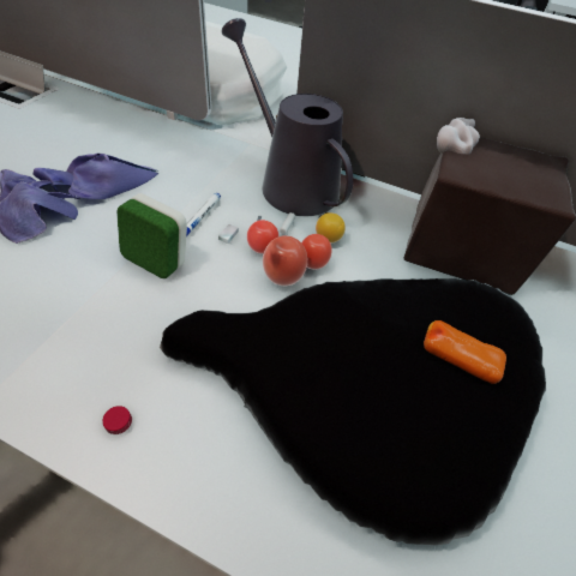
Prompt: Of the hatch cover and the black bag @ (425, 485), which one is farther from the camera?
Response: the hatch cover

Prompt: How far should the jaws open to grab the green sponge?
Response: approximately 11 cm

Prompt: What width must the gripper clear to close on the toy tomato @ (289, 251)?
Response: approximately 7 cm

